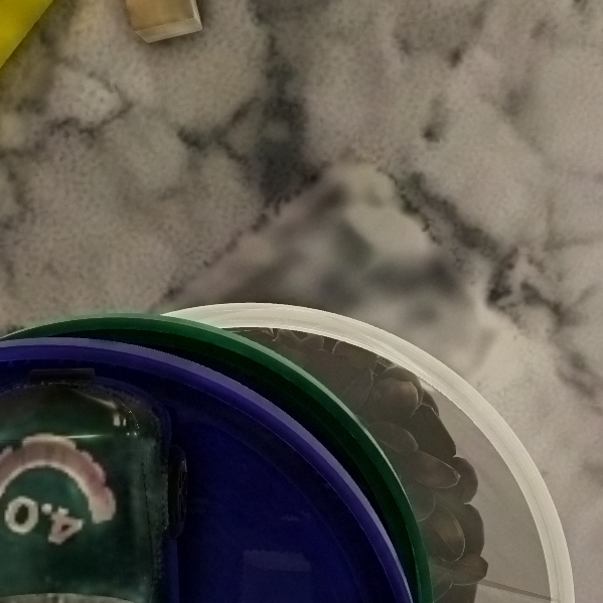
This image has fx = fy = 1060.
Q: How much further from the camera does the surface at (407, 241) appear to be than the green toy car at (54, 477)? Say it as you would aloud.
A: One hundred fifty-eight millimetres
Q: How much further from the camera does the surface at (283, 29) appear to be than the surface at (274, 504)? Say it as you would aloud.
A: One hundred thirty-seven millimetres
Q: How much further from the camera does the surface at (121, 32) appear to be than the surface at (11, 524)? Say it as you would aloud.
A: One hundred fifty-one millimetres
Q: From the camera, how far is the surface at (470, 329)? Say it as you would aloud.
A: Two hundred seventy-three millimetres
